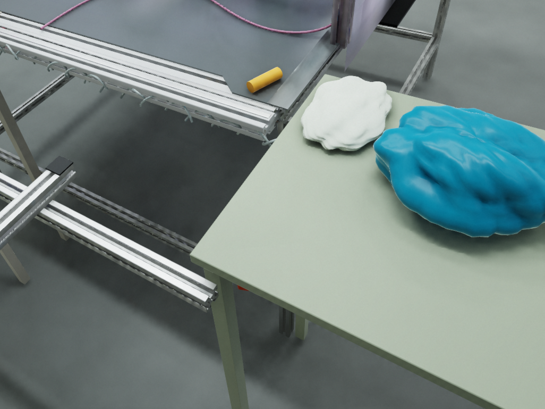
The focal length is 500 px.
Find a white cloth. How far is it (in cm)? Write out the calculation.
Position in the image: (334, 108)
Edge pixels: (309, 105), (384, 122)
Apparent size = sqrt((384 - 309)^2 + (122 - 105)^2) = 77 px
Real size ≈ 11.4 cm
Distance = focal length * real size / apparent size = 500 * 11.4 / 77 = 74.0 cm
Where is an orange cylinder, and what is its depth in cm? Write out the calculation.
Position in the image: (267, 80)
Edge pixels: (247, 88), (281, 71)
Apparent size = sqrt((281 - 247)^2 + (88 - 71)^2) = 38 px
Real size ≈ 6.5 cm
Distance = focal length * real size / apparent size = 500 * 6.5 / 38 = 85.5 cm
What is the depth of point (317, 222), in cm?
64.1
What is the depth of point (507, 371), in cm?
48.9
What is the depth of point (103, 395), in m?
1.288
